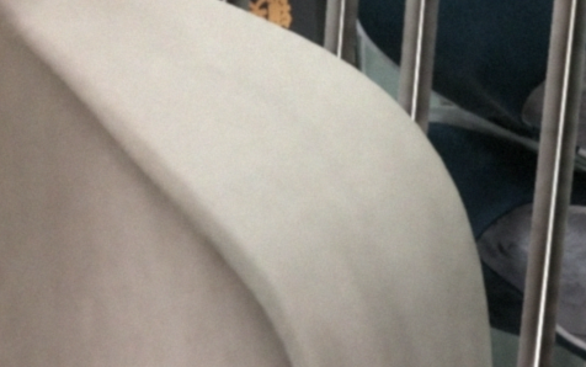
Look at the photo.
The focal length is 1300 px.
- farther one between the spot at x=102, y=49 and the spot at x=236, y=223: the spot at x=102, y=49
- the spot at x=399, y=306 or the spot at x=195, y=68 farther away: the spot at x=195, y=68
- measured depth of the spot at x=360, y=333: 5.5 inches
- camera range to the spot at x=385, y=69: 29.5 inches
- the spot at x=323, y=191 camera range: 5.8 inches
